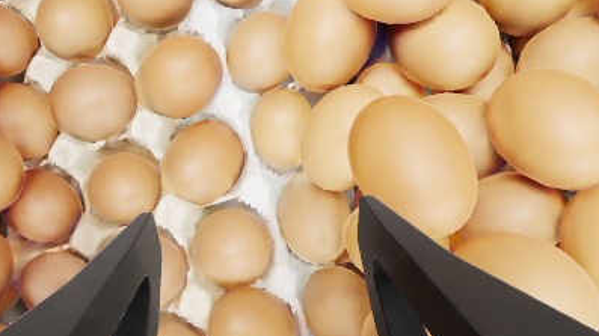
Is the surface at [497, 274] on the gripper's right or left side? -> right
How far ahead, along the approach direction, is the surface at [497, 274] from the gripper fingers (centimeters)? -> 2.0
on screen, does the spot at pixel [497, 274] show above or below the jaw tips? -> below
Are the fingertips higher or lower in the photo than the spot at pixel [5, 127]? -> lower
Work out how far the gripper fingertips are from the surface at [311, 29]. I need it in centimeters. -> 12.3
